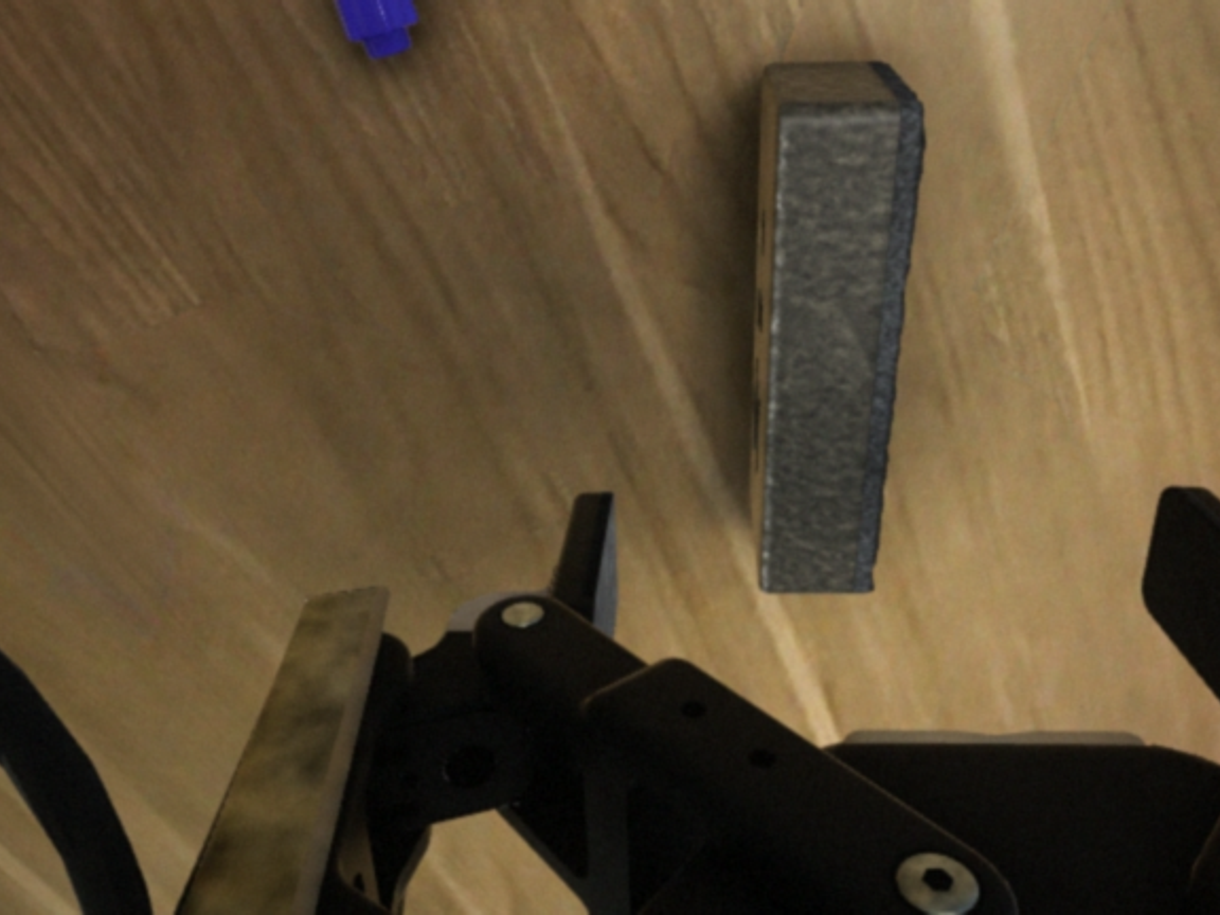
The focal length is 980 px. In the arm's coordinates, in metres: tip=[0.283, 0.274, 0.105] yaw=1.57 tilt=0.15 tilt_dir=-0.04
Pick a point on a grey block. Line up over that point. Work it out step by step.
Grey block: pixel (846, 280)
Spot straight below the gripper: (828, 359)
Gap right in the image ≈ 0.002 m
Gap up in the image ≈ 0.019 m
Image right, in the arm's axes = (cos(yaw), sin(yaw)) = (cos(1.57), sin(1.57)) = (0.001, 1.000)
Image up, in the arm's axes = (-sin(yaw), cos(yaw)) = (-1.000, 0.001)
Move = gap right × image right + gap up × image up = 0.002 × (0.001, 1.000) + 0.019 × (-1.000, 0.001) = (-0.019, 0.002) m
New position = tip + move = (0.283, 0.274) + (-0.019, 0.002) = (0.264, 0.276) m
Length of the move = √((-0.019)² + 0.002²) = 0.019 m
Already lined up (within 0.02 m)? 0.019 < 0.02, so yes
